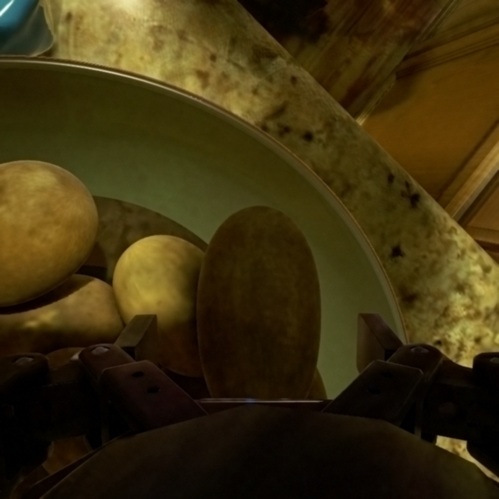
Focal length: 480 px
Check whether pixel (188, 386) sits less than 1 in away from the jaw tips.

nope

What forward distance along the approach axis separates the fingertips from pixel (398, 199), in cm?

roughly 12.6 cm

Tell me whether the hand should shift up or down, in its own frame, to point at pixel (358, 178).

up

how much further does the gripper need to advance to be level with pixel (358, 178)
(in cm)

roughly 12.0 cm

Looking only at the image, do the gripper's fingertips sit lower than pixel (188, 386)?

nope

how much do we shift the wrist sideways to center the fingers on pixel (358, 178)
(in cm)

right: 6.4 cm

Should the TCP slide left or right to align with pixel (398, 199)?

right

